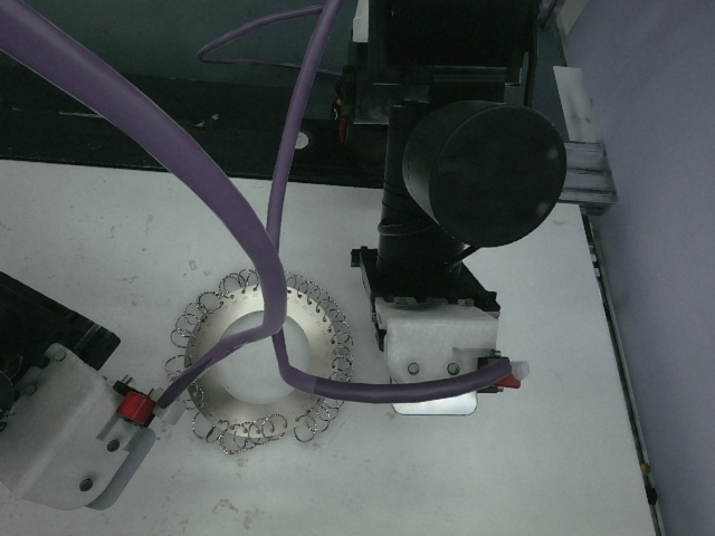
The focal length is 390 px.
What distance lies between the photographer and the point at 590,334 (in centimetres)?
40.9

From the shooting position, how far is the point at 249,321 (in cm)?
38.1

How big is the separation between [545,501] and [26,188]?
1.934 ft

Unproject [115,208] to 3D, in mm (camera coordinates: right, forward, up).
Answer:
(-253, 413, 63)

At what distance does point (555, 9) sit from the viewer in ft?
1.819

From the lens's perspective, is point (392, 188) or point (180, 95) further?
point (180, 95)

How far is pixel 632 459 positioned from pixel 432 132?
0.378m

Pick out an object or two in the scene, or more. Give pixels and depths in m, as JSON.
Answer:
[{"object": "keyring", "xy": [209, 393], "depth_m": 0.349}]

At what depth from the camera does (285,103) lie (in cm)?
48.6

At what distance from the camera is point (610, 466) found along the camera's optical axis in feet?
1.183

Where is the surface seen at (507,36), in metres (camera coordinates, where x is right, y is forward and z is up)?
(0.076, 0.198, 0.117)

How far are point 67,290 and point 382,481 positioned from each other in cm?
34.0

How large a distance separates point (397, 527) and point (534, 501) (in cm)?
12.3

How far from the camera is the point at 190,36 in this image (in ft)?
1.693

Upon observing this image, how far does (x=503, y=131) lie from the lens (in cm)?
15.2

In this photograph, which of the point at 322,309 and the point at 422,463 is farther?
the point at 322,309

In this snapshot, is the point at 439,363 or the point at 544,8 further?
the point at 544,8

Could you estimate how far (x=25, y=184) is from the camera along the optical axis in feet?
1.358
